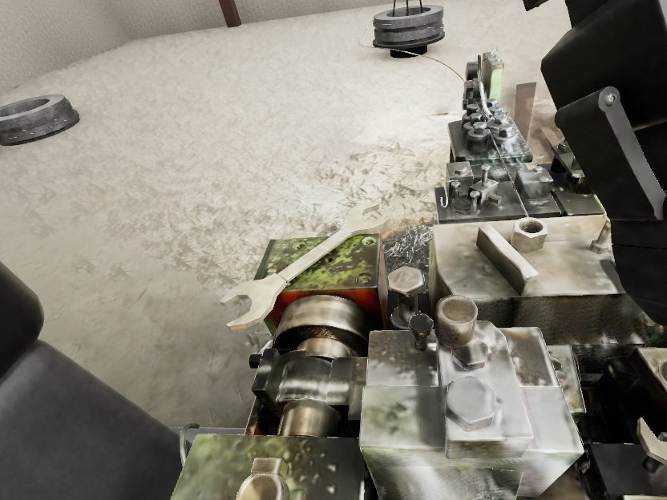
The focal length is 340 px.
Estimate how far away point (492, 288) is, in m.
0.272
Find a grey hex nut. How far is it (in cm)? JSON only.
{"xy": [526, 239], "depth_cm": 28.6}
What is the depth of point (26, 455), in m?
0.257
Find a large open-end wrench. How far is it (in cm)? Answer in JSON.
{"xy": [257, 295], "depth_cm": 34.9}
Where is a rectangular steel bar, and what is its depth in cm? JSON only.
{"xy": [490, 245], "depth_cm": 28.3}
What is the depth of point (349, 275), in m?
0.366
